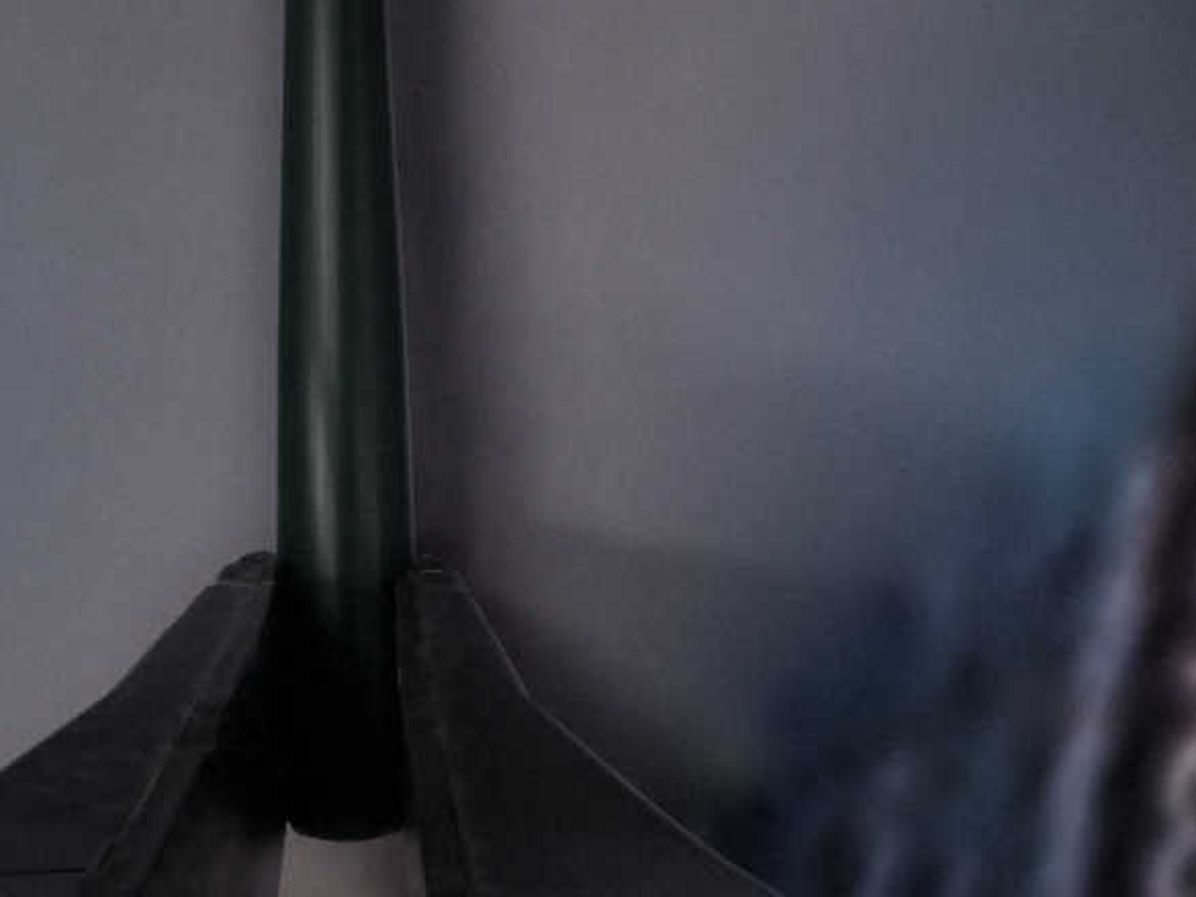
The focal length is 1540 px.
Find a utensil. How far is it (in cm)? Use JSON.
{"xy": [354, 569], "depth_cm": 13.6}
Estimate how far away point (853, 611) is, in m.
0.158
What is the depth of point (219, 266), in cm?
16.6
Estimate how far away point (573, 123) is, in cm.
16.4
